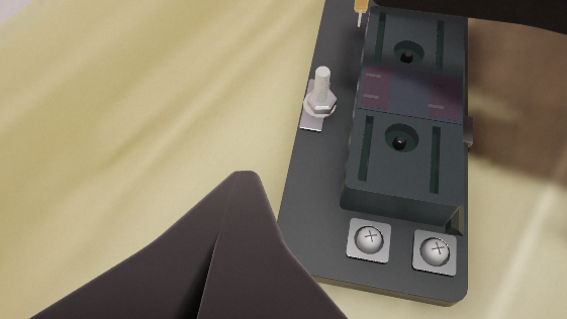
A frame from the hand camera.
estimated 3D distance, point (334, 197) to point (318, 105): 1 inch
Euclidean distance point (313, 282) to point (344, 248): 3 inches
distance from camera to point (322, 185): 5 inches
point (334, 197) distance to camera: 5 inches
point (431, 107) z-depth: 5 inches
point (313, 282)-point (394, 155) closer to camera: point (313, 282)
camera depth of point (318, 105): 5 inches
